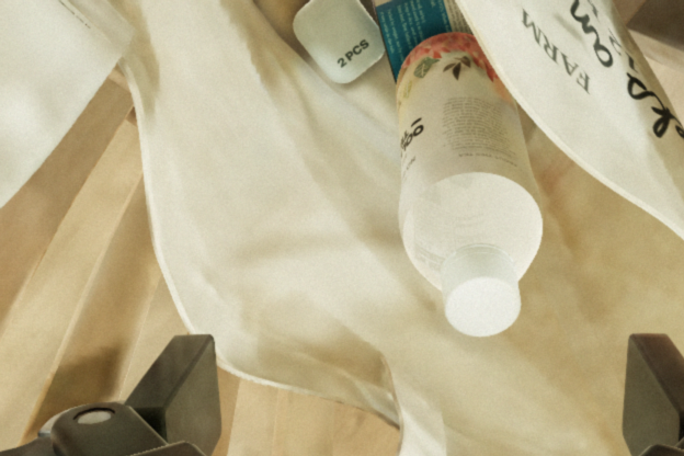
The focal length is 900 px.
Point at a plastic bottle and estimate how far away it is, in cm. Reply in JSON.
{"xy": [456, 106], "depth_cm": 42.4}
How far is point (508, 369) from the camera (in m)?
0.377
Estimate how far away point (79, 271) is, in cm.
107.5
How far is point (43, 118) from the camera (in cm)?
20.7
